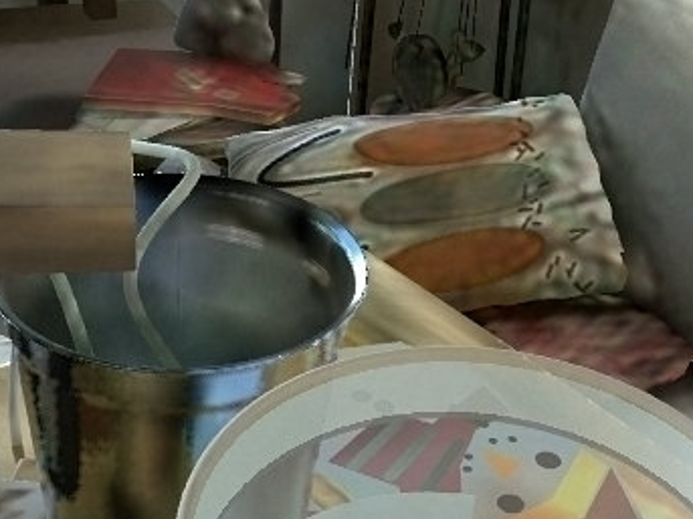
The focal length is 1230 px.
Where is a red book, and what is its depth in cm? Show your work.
Location: (146, 67)
Edge pixels: (97, 75), (296, 94)
Span in pixels = √((296 - 97)² + (94 - 75)²) = 200 px
Actual span ≈ 25.1 cm
Depth = focal length · actual span / span in pixels = 1230 · 25.1 / 200 = 154.4 cm
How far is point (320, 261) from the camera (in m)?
0.34
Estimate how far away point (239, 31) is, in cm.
163.4
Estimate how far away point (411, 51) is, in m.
1.74
